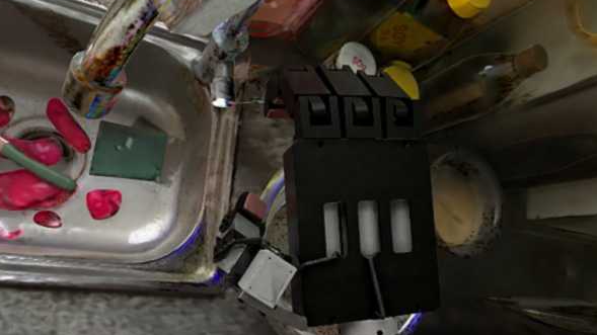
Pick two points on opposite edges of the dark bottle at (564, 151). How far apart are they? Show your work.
Actual span ≈ 5.4 cm
Edges: (559, 132), (568, 166)
Span in pixels = √((568 − 559)² + (166 − 132)²) = 35 px
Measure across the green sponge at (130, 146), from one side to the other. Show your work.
Actual span ≈ 8.3 cm
Edges: (124, 177), (134, 127)
Span in pixels = √((134 − 124)² + (177 − 127)²) = 51 px
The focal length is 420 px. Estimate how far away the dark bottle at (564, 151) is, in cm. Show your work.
Depth = focal length × actual span ÷ span in pixels = 420 × 5.4 ÷ 35 = 64.8 cm
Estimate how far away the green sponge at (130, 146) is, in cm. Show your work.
Depth = focal length × actual span ÷ span in pixels = 420 × 8.3 ÷ 51 = 68.4 cm
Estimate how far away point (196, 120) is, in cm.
63.2
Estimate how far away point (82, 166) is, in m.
0.642
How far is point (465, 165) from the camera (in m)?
0.726
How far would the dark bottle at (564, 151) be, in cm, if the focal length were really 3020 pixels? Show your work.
Depth = focal length × actual span ÷ span in pixels = 3020 × 5.4 ÷ 35 = 465.9 cm
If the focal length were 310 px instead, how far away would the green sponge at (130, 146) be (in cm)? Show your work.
Depth = focal length × actual span ÷ span in pixels = 310 × 8.3 ÷ 51 = 50.5 cm
